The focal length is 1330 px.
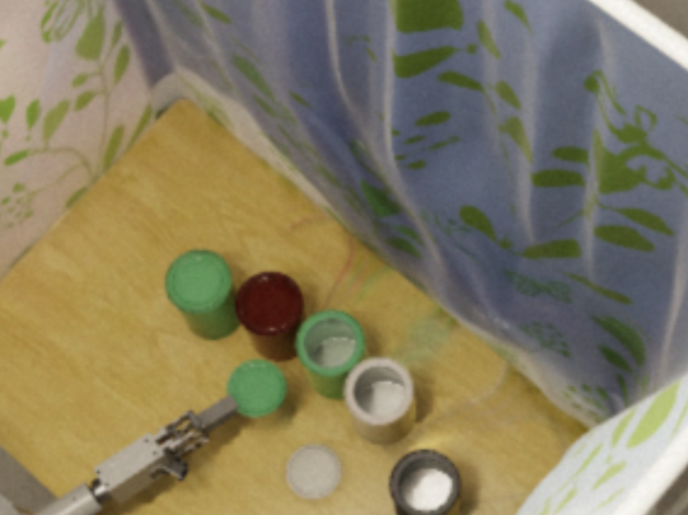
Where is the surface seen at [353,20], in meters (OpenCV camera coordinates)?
(0.010, -0.243, 1.385)

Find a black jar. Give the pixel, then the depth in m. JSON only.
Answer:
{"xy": [426, 472], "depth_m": 2.035}

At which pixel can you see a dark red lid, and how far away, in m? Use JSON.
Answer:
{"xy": [278, 309], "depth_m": 2.004}

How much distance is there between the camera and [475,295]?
1764 mm

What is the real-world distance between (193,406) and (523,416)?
521 millimetres

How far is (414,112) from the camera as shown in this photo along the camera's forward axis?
4.670 ft

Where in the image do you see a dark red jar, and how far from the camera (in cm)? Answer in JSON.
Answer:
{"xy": [268, 348], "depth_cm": 205.9}

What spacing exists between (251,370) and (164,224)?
1.235 ft

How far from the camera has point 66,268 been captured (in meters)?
2.21

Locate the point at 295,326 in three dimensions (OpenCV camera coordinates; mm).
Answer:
(-73, 105, 2008)

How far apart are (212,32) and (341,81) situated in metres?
0.33

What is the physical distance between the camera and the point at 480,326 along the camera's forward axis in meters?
1.89

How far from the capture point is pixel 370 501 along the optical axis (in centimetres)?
203.0

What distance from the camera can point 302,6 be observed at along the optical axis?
1.46 m

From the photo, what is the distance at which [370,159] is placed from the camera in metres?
1.71

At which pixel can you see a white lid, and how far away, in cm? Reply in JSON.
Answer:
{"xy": [319, 472], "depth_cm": 205.0}

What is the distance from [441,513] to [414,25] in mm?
845

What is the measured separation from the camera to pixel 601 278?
149.7cm

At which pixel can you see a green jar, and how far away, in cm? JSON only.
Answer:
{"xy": [322, 360], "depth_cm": 211.2}

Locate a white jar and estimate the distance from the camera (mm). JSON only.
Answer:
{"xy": [382, 411], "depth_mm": 2074}
